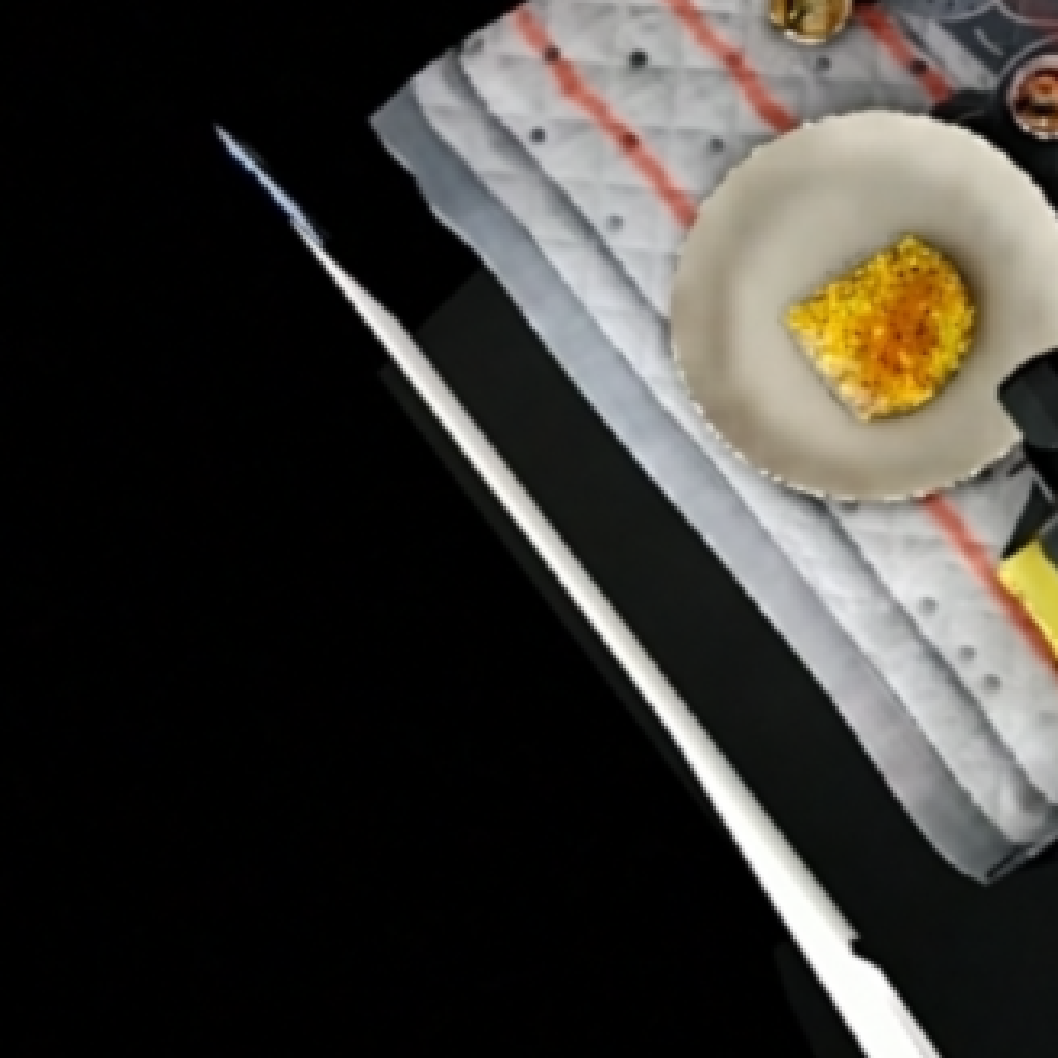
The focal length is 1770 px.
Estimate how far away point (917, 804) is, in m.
0.85
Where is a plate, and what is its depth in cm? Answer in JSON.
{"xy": [730, 288], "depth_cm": 90.3}
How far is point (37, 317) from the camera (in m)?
0.75
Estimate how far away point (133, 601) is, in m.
0.76
